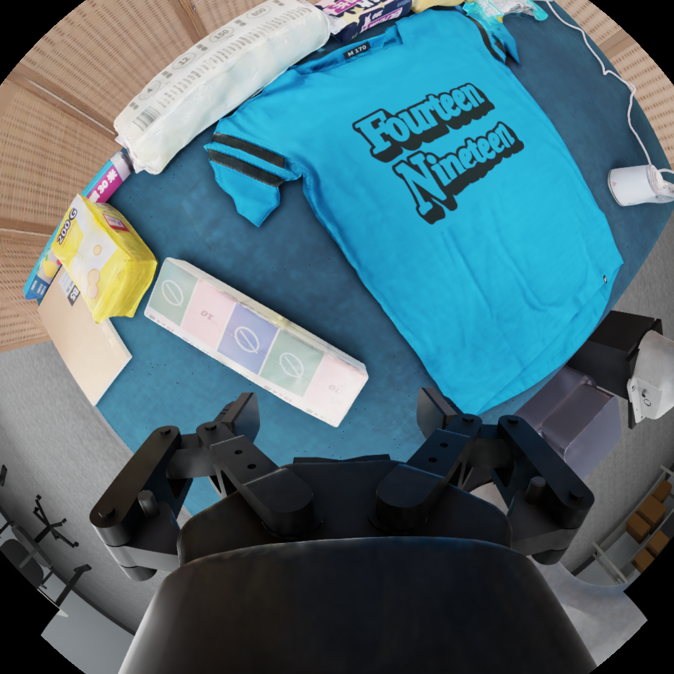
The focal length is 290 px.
1. What is the distance between the camera and pixel (441, 158)?
A) 31.2 cm
B) 17.5 cm
A)
2. From the camera, how far is the yellow snack bag located at (121, 284)?
A) 27.6 cm
B) 46.9 cm
A)
3. So how much further back is pixel (570, 399) than the white steamer located at (626, 187), then?
A) 7.5 cm
B) 17.9 cm
C) 27.6 cm
D) 11.6 cm
B)
4. Answer this for the image: pixel (345, 235) closer to the camera than pixel (489, 467)?
A) No
B) Yes
A)
5. what is distance of the blue shirt located at (482, 205) to the camera
A) 32.4 cm
B) 64.7 cm
A)
6. Give me the depth of pixel (135, 339).
A) 9.1 cm
B) 68.5 cm
C) 35.0 cm
D) 17.8 cm
C)
